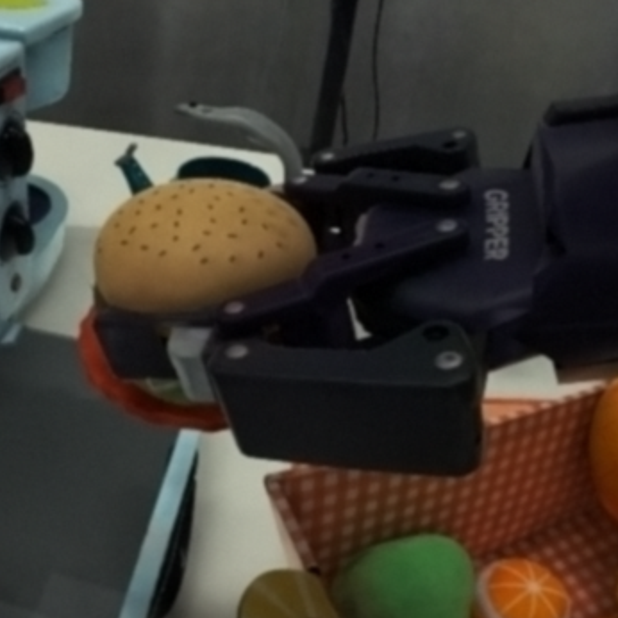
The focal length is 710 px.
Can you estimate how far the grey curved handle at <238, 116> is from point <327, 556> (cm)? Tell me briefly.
Estimated: 31.9 centimeters.
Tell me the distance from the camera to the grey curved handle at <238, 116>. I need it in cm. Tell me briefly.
Somewhere near 50.0 centimeters.
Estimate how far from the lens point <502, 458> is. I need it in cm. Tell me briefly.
Roughly 33.5 centimeters.
